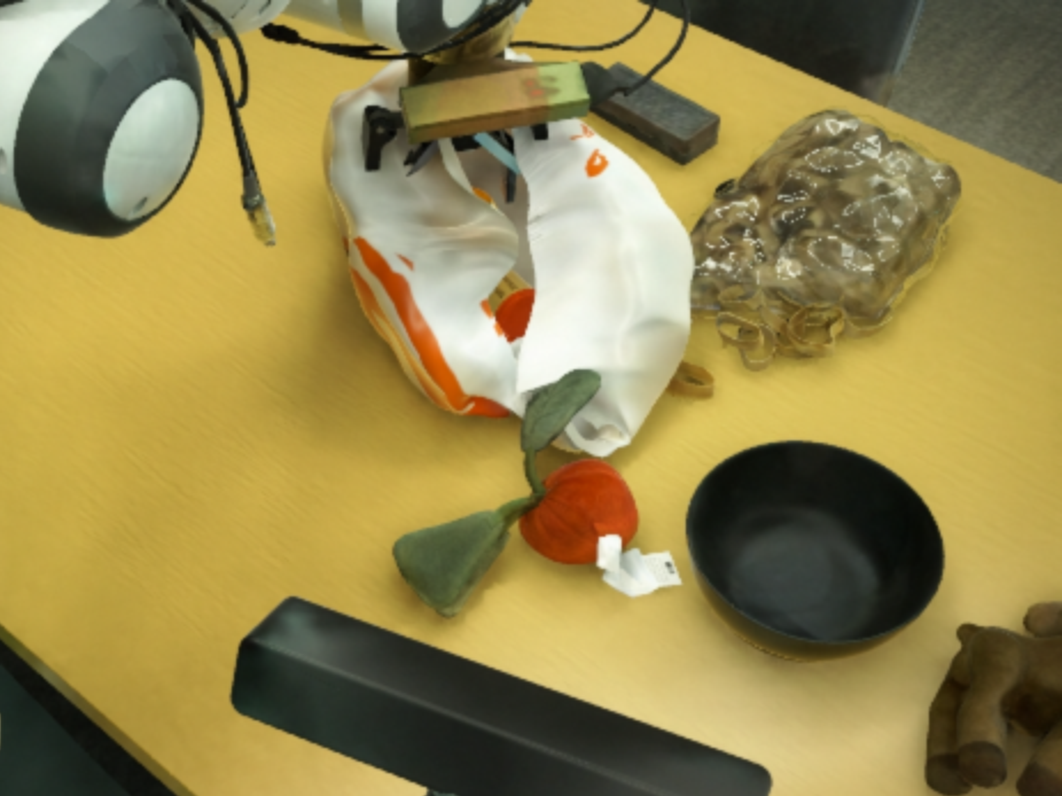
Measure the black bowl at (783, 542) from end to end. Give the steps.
Actual span: about 16.9 cm
Endpoints: (688, 551), (945, 551)
Span in the image = 945 - 688 = 257 px
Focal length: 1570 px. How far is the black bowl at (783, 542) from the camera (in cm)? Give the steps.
Distance from the camera = focal length * actual span / span in the image = 1570 * 16.9 / 257 = 103.2 cm
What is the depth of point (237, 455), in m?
1.24
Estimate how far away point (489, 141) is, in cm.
123.8
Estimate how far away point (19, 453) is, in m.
1.26
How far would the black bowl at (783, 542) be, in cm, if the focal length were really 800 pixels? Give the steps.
Distance from the camera = focal length * actual span / span in the image = 800 * 16.9 / 257 = 52.6 cm
